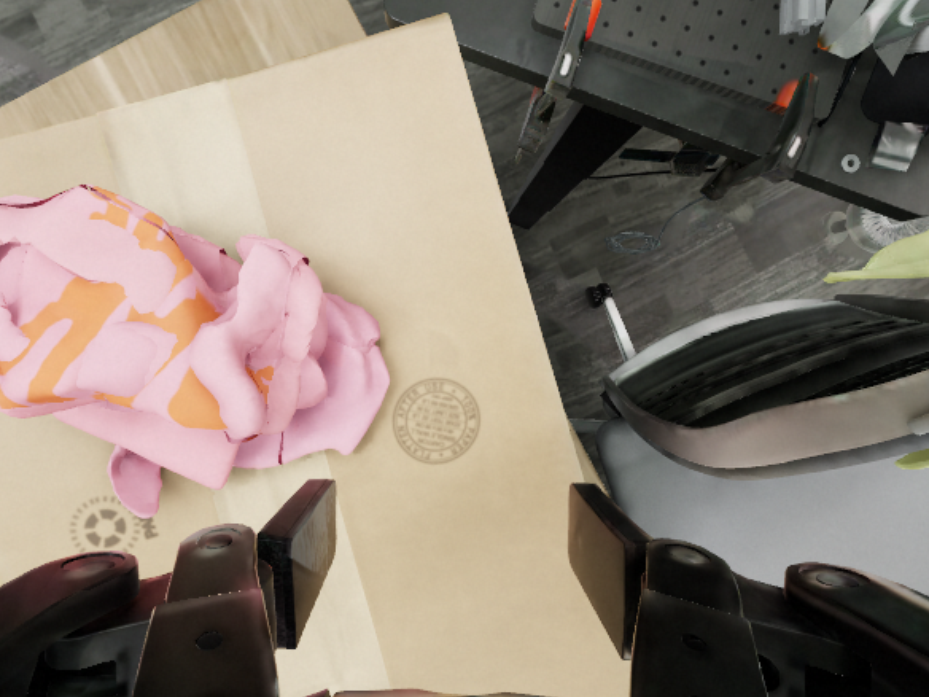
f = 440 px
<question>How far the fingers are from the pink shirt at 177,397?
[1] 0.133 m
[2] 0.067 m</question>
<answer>[1] 0.133 m</answer>
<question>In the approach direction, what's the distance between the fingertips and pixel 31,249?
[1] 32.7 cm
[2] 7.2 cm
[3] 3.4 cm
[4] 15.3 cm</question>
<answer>[2] 7.2 cm</answer>
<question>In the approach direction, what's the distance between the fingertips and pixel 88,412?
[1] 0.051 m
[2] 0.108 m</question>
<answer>[2] 0.108 m</answer>
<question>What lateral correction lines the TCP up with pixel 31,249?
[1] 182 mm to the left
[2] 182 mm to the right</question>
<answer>[1] 182 mm to the left</answer>
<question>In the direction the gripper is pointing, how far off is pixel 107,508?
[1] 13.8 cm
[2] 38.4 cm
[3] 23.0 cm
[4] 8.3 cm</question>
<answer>[1] 13.8 cm</answer>
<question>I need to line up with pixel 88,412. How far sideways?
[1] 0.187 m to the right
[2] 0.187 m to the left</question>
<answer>[2] 0.187 m to the left</answer>
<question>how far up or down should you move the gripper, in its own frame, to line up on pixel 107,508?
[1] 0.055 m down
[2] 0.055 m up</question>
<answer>[1] 0.055 m down</answer>
